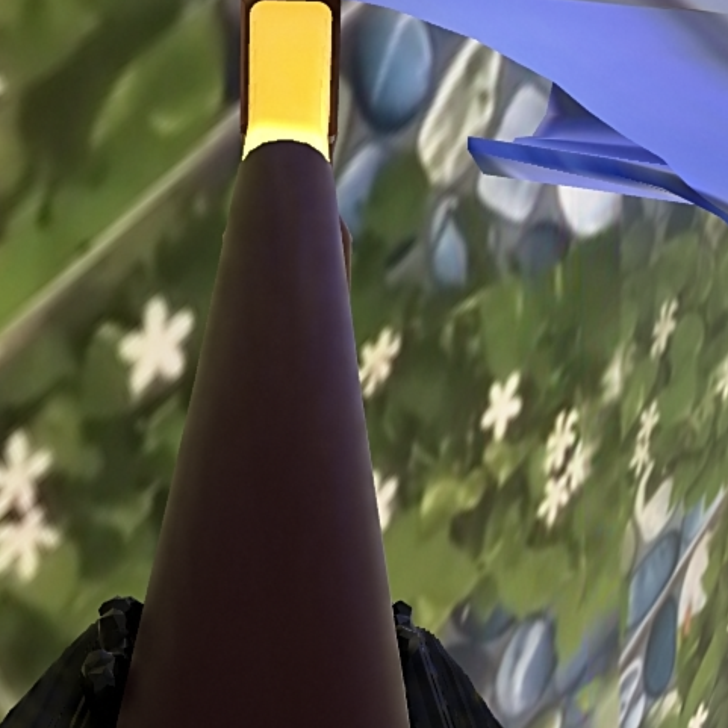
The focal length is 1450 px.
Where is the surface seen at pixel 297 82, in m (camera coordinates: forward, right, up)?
(0.229, -0.011, 0.045)

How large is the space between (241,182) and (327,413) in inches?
2.98

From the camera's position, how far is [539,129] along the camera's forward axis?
434 millimetres

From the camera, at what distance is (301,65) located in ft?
0.782

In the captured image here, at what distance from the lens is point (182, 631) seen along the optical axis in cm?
7.9

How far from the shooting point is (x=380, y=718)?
0.244 feet

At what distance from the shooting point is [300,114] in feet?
0.693

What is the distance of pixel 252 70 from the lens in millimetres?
241

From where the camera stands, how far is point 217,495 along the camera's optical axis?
9.4 cm

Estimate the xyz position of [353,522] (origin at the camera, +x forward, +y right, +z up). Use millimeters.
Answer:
(93, -1, -10)

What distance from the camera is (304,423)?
0.344ft

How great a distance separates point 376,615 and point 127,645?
0.014 m

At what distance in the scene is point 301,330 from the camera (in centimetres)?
12.3

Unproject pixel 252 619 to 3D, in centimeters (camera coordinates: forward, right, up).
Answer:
(7.9, -0.6, -1.4)

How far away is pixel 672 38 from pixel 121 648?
0.611ft
